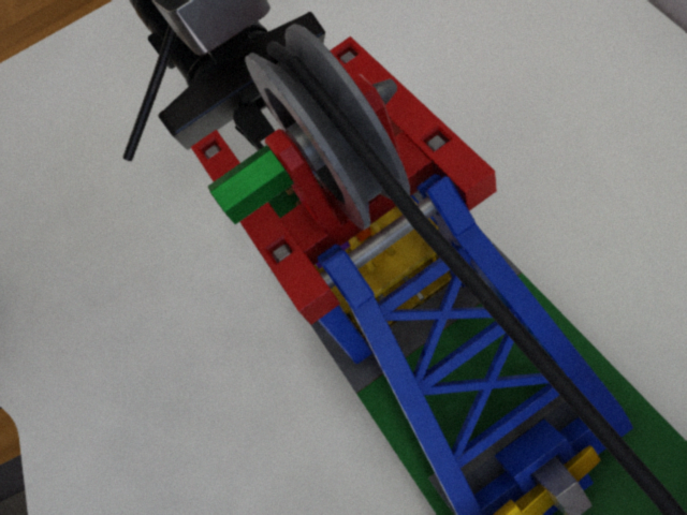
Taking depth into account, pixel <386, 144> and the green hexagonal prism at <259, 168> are 4cm apart.
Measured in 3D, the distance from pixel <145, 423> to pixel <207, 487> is 7cm.
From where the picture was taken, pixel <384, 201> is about 23cm away.
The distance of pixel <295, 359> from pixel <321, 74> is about 26cm.
